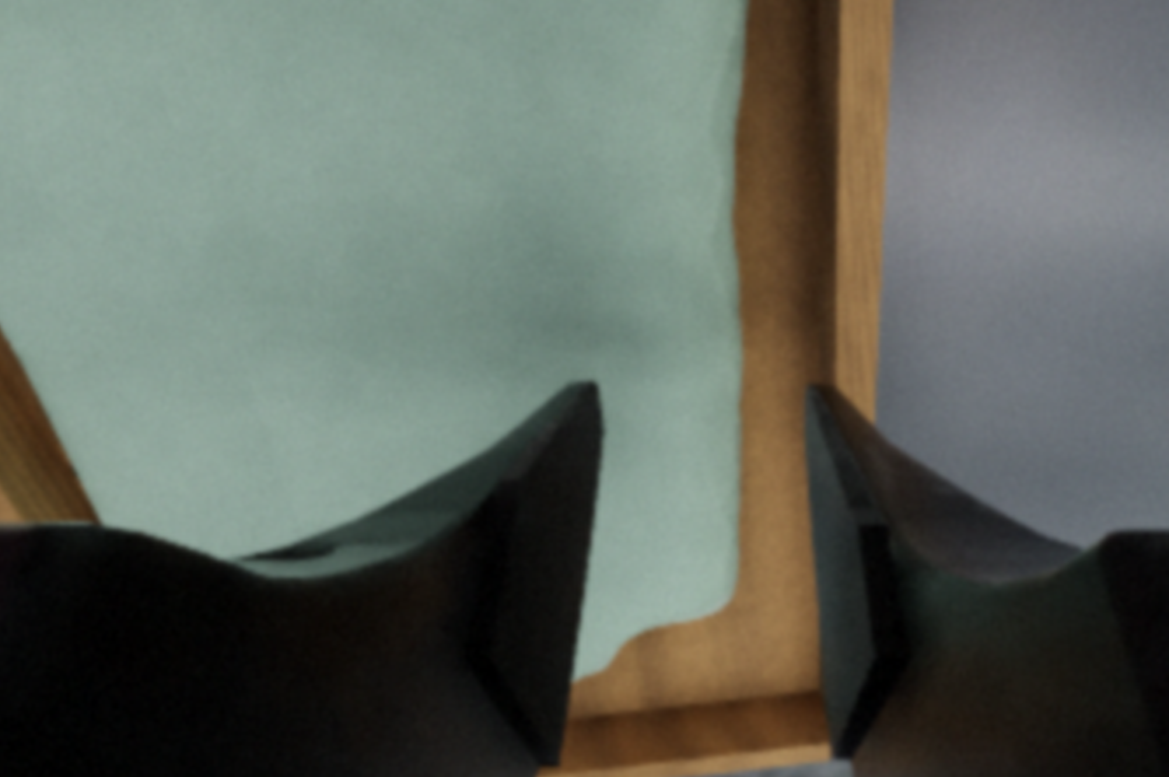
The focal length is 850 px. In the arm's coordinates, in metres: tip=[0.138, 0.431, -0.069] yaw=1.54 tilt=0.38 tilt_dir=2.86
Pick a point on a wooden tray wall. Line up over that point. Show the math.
Wooden tray wall: pixel (855, 110)
Spot straight below the gripper: (682, 308)
Gap right in the image ≈ 0.029 m
Gap up in the image ≈ 0.040 m
Image right, in the arm's axes = (cos(yaw), sin(yaw)) = (cos(1.54), sin(1.54)) = (0.031, 1.000)
Image up, in the arm's axes = (-sin(yaw), cos(yaw)) = (-1.000, 0.031)
Move = gap right · image right + gap up · image up = 0.029 · (0.031, 1.000) + 0.040 · (-1.000, 0.031) = (-0.039, 0.030) m
New position = tip + move = (0.138, 0.431) + (-0.039, 0.030) = (0.099, 0.461) m
Distance to move = √((-0.039)² + 0.030²) = 0.049 m
Lined up before the move (within 0.02 m)? 0.049 ≥ 0.02, so no
